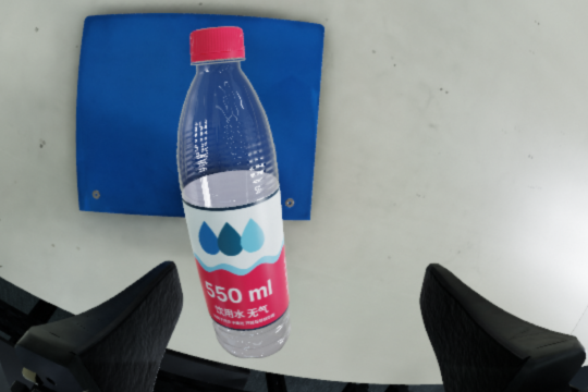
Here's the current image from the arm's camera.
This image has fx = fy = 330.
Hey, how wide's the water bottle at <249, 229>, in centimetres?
5.9 centimeters
